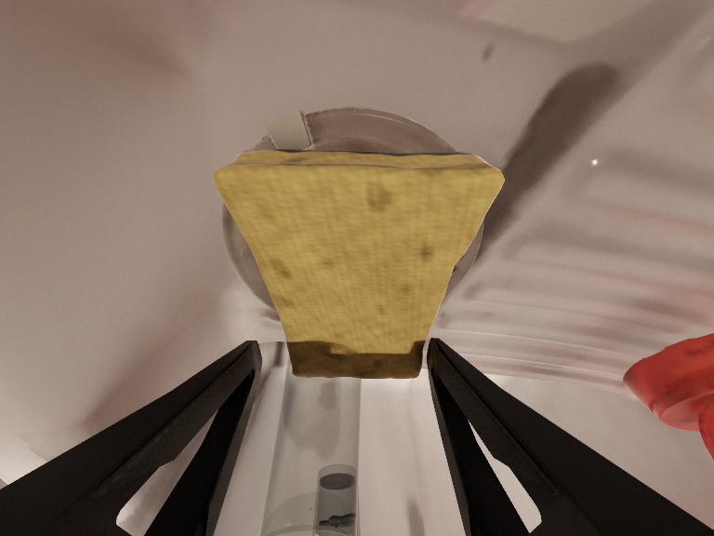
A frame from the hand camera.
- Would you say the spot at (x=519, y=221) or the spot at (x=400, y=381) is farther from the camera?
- the spot at (x=400, y=381)
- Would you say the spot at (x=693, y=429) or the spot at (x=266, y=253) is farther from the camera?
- the spot at (x=693, y=429)
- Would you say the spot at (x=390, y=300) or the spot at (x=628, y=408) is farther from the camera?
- the spot at (x=628, y=408)
